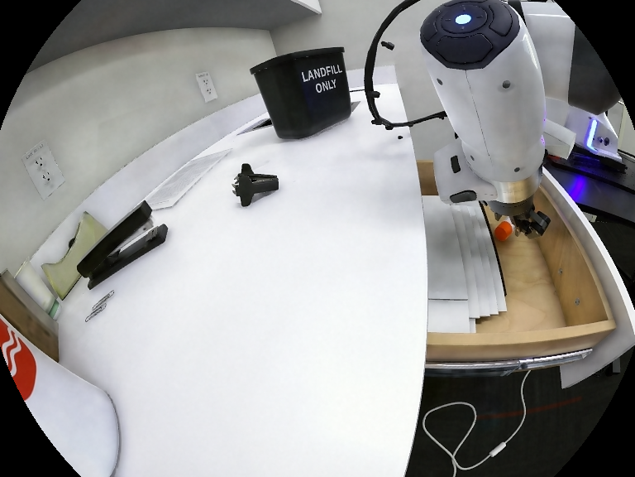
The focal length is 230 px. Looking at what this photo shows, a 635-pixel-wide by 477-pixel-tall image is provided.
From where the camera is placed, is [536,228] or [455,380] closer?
[536,228]

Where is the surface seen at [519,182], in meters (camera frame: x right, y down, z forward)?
(0.178, -0.049, 0.145)

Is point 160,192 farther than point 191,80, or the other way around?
point 191,80

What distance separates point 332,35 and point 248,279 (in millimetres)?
1299

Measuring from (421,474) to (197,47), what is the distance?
1.711m

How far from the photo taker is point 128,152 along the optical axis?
0.425m

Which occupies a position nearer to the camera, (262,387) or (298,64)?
(262,387)

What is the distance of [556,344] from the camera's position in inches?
4.72

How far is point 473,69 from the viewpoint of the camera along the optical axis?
3.15 inches

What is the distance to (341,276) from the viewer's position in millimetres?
152

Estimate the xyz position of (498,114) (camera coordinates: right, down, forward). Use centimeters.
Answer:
(10.8, -7.4, 9.4)

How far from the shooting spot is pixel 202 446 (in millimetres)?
79

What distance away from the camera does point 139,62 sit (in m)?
0.372

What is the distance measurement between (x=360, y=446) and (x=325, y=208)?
18.9 centimetres

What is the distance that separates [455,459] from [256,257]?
38.78 inches

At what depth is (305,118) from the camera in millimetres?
382

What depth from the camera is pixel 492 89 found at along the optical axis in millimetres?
82
